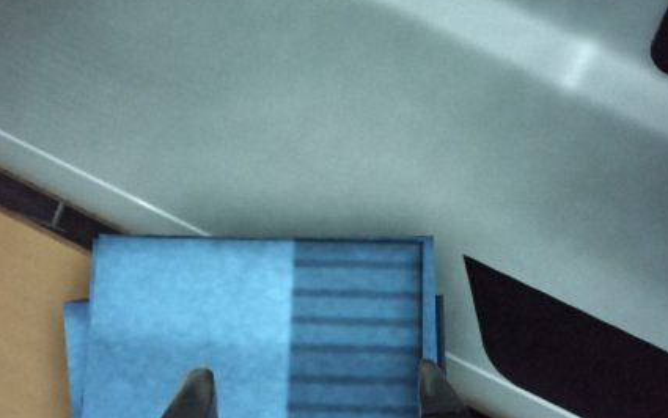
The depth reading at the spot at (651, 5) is 8.8 inches.
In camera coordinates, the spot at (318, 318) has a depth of 7.4 inches.
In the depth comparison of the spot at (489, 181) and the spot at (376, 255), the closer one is the spot at (376, 255).
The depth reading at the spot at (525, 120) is 8.7 inches.
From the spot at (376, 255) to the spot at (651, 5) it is 4.6 inches.
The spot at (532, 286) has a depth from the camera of 8.4 inches.
